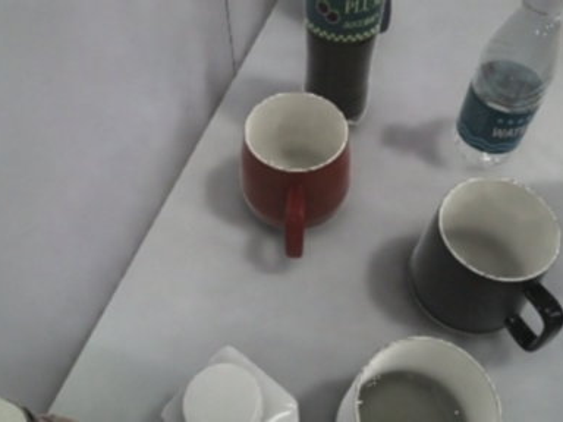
What's the camera's distance to the black cup at column 499, row 241?
around 45.2 centimetres
Find the distance between the red cup at column 273, row 180 and the black cup at column 499, row 241.
around 19.3 centimetres
Figure out whether the red cup at column 273, row 180 or the spot at column 255, row 56 is nearer the camera.
the red cup at column 273, row 180
Estimate how far the clear water bottle at column 521, row 44 lies from the spot at column 398, row 63 in the physical scene.
around 19.6 centimetres
What's the camera's distance to the spot at column 184, row 364?
around 41.8 centimetres
Give me the range from the camera to the clear water bottle at column 521, row 44.
around 39.6 centimetres
Please report the distance between the lens and the spot at column 247, row 90.
around 56.4 centimetres
